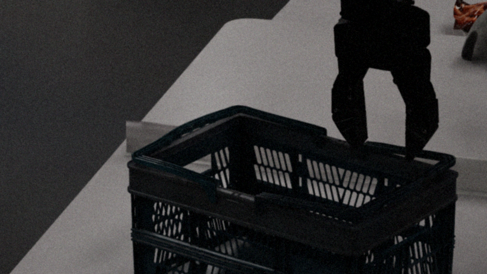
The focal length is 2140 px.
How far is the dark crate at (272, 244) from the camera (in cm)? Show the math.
Real span ≈ 35.0 cm
Edges: (131, 209), (455, 209)
Span in the image = 455 - 131 = 324 px
Depth = focal length × real span / span in the image = 2140 × 35.0 / 324 = 231.2 cm
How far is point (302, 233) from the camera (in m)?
2.18
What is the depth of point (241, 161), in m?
2.46
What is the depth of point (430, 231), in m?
2.27
